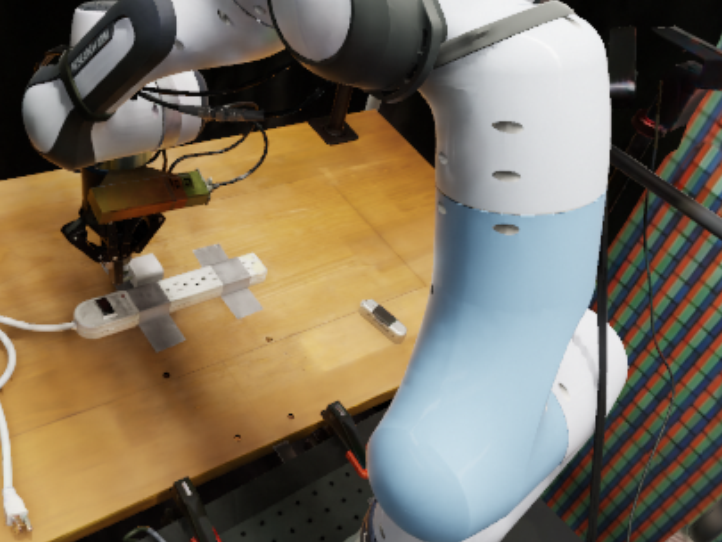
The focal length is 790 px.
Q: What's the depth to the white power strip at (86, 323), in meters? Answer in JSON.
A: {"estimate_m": 1.039}
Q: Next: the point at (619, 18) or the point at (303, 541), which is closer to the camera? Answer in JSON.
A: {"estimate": "point at (303, 541)"}
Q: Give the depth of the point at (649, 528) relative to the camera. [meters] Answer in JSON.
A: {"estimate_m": 1.536}
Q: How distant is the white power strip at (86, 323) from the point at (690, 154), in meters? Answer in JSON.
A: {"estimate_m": 0.942}
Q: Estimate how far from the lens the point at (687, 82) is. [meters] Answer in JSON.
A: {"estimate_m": 1.013}
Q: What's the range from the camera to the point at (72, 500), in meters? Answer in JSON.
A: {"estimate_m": 0.896}
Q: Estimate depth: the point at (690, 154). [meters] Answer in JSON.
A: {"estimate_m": 1.247}
